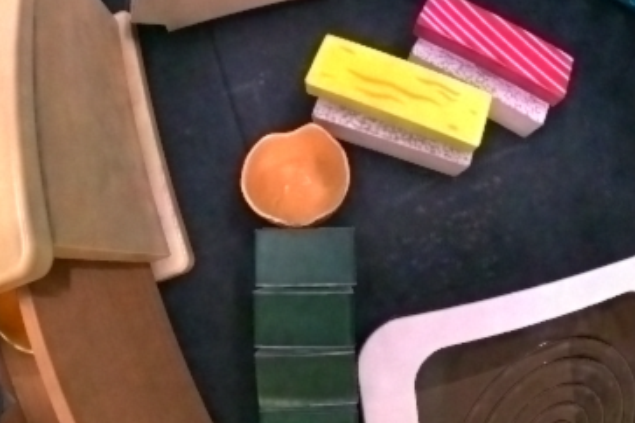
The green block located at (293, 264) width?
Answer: 0.020 m
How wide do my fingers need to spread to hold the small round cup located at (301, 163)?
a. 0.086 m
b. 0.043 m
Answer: b.
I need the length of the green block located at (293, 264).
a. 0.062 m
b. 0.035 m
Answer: b.
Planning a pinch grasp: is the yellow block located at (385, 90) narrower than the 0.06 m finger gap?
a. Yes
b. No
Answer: a.
